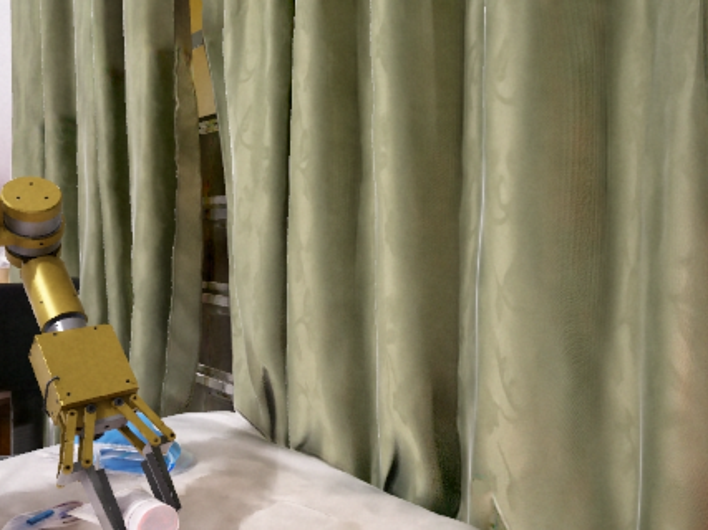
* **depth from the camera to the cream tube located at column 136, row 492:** 64 cm
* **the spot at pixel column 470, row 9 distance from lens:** 67 cm
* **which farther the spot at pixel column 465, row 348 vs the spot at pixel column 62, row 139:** The spot at pixel column 62, row 139
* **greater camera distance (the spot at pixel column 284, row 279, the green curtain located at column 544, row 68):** The spot at pixel column 284, row 279
